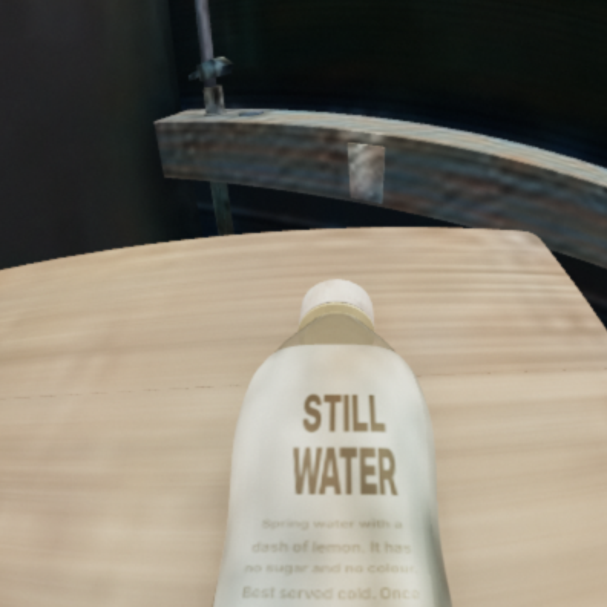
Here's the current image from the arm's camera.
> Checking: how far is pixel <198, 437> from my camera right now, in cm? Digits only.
17.7
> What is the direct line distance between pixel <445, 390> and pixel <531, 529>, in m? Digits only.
0.073
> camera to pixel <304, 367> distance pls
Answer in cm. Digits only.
12.9
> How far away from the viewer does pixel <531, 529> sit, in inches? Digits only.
5.2
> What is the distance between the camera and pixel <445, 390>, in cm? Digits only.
18.9
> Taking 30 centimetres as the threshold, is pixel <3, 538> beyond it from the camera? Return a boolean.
False
